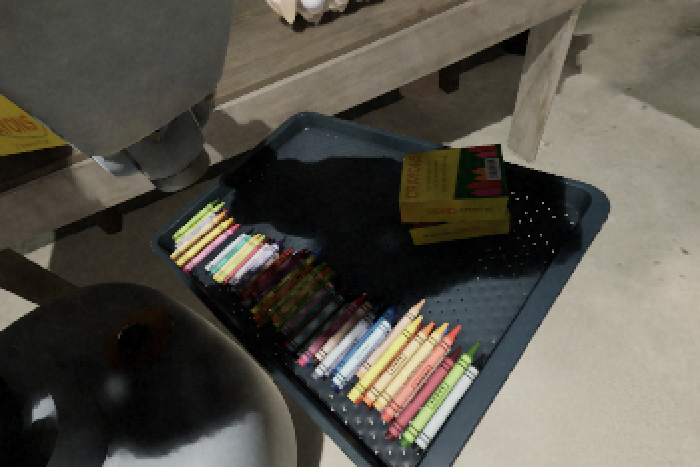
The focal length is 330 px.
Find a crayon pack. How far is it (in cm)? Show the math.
Pixel: (459, 170)
Edges: (401, 186), (506, 181)
Size in the image = sqrt((506 - 401)**2 + (186 - 181)**2) = 105 px
Physical size ~ 8.9 cm
Distance from the camera = focal length * physical size / size in the image = 330 * 8.9 / 105 = 28.0 cm
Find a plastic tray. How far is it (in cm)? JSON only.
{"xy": [589, 208], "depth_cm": 28.9}
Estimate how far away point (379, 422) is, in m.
0.26
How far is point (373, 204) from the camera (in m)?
0.40
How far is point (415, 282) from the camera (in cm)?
32.0
